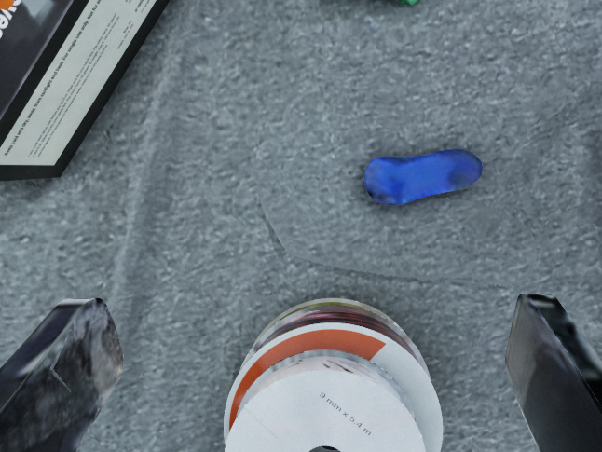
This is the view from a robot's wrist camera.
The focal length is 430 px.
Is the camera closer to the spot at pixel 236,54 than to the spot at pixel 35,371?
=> no
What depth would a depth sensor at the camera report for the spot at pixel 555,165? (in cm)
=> 21.3 cm
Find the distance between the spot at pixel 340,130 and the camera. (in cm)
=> 22.7 cm
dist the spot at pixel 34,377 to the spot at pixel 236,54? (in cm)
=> 18.8 cm
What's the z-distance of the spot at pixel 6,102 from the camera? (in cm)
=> 17.8 cm
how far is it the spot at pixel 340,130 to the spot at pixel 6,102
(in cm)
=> 14.6 cm
